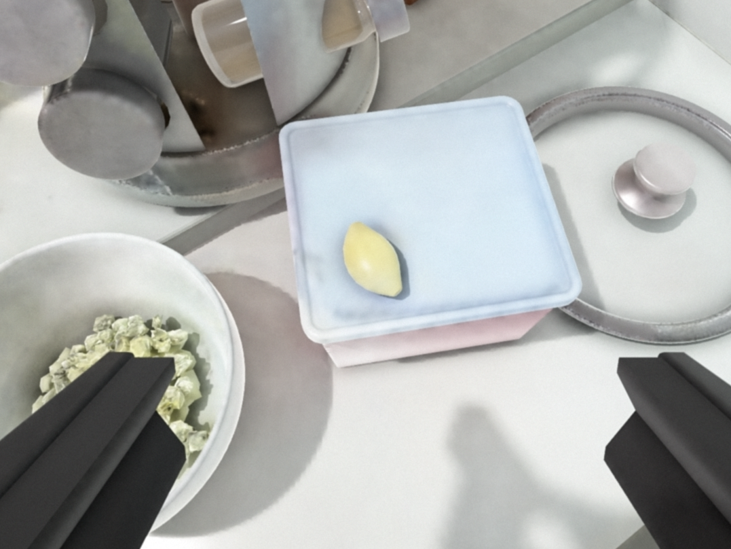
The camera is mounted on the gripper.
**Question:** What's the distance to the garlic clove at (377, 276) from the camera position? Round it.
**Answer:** 20 cm, roughly.

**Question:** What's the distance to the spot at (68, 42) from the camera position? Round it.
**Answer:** 17 cm, roughly.

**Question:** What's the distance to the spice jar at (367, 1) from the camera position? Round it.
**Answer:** 24 cm, roughly.

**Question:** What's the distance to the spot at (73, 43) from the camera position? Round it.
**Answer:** 18 cm, roughly.

